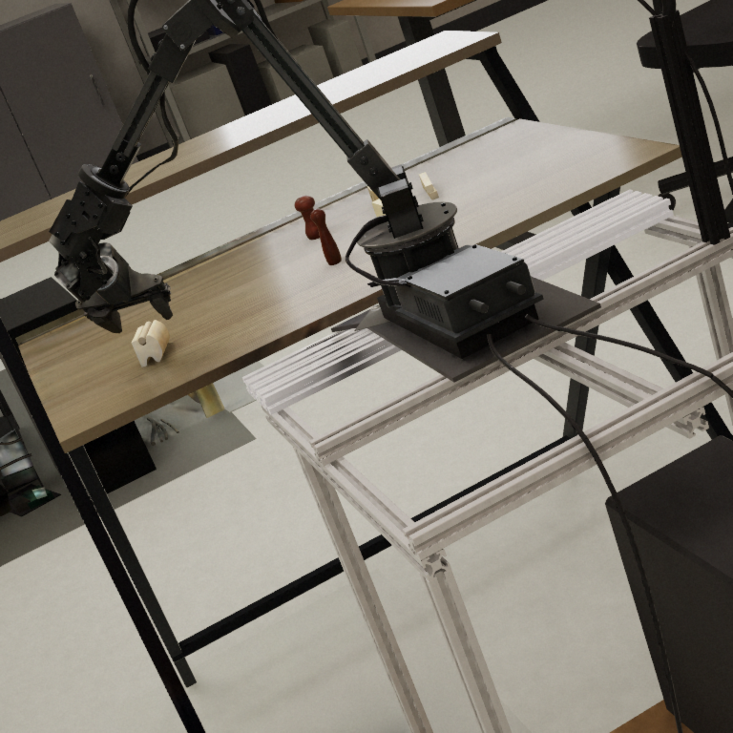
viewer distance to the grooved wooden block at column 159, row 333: 1.41 m.
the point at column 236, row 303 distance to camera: 1.50 m.
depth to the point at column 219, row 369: 1.32 m.
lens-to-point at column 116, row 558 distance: 1.57 m.
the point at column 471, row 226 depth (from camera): 1.46 m.
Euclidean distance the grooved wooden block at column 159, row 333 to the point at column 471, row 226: 0.39 m.
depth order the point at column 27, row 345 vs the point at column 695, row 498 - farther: The point at column 27, row 345.
